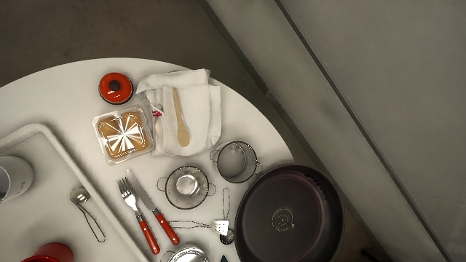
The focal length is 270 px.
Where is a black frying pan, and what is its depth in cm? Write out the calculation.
Position in the image: (298, 208)
Opposite edges: (236, 212), (344, 212)
Apparent size = 344 - 236 = 108 px
Actual size: about 29.5 cm
Depth = focal length * actual size / apparent size = 270 * 29.5 / 108 = 73.8 cm
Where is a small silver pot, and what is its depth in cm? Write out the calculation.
Position in the image: (242, 156)
Opposite edges: (225, 142), (245, 181)
Apparent size = sqrt((245 - 225)^2 + (181 - 142)^2) = 44 px
Actual size: about 10.2 cm
Depth = focal length * actual size / apparent size = 270 * 10.2 / 44 = 62.6 cm
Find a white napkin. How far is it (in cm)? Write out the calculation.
Position in the image: (156, 89)
Opposite edges: (176, 70), (182, 155)
Apparent size = sqrt((182 - 176)^2 + (155 - 70)^2) = 85 px
Actual size: about 19.2 cm
Depth = focal length * actual size / apparent size = 270 * 19.2 / 85 = 61.0 cm
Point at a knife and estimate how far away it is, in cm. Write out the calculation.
Position in the image: (165, 223)
Opposite edges: (126, 172), (178, 244)
Apparent size = sqrt((178 - 126)^2 + (244 - 172)^2) = 89 px
Actual size: about 20.5 cm
Depth = focal length * actual size / apparent size = 270 * 20.5 / 89 = 62.2 cm
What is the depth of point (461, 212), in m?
0.919
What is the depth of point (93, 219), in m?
0.568
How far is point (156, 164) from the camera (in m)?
0.619
